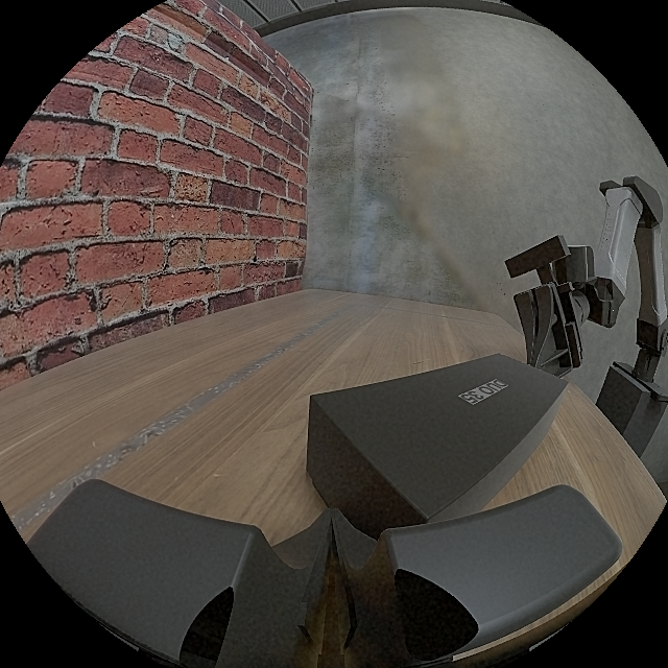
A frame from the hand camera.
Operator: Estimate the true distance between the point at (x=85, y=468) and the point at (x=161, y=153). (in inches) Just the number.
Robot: 19.9
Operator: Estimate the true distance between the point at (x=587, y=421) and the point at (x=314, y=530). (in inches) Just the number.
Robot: 13.0
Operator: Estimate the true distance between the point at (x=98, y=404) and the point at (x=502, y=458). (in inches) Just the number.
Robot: 12.8
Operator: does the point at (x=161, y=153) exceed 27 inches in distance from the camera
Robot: no
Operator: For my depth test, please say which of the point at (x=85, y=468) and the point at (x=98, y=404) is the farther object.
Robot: point at (x=98, y=404)
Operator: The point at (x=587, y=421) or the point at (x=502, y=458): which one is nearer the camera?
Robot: point at (x=502, y=458)
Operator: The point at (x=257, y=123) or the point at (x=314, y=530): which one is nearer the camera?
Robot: point at (x=314, y=530)
